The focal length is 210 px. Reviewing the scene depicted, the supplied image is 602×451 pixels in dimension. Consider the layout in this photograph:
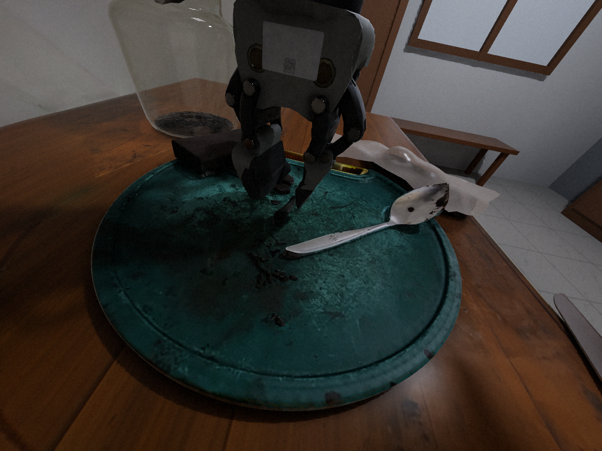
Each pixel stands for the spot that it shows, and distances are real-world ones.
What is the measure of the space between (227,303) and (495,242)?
0.288m

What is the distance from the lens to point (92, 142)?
0.854 feet

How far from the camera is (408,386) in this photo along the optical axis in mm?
117

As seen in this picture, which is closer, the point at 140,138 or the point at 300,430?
the point at 300,430

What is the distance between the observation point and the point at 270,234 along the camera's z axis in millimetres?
181

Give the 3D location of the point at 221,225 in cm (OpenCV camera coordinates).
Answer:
(-6.8, 0.0, 18.0)

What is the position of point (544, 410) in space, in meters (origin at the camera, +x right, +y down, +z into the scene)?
(0.139, 0.106, 0.120)

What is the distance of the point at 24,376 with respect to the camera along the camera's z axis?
97 mm

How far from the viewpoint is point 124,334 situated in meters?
0.104

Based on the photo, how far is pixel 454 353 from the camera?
135 millimetres

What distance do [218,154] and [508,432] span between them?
0.983ft

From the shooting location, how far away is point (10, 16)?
273 mm

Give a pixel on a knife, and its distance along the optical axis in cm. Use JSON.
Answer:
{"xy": [576, 327], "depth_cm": 16.4}

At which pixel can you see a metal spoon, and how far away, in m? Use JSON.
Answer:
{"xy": [431, 203], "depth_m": 0.218}

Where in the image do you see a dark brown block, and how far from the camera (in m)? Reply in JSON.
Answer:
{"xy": [214, 157], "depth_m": 0.226}

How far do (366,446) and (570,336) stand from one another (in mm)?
188

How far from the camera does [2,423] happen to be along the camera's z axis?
0.086 metres

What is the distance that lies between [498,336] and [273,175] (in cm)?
20.8

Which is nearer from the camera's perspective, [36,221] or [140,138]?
[36,221]

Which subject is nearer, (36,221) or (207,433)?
(207,433)
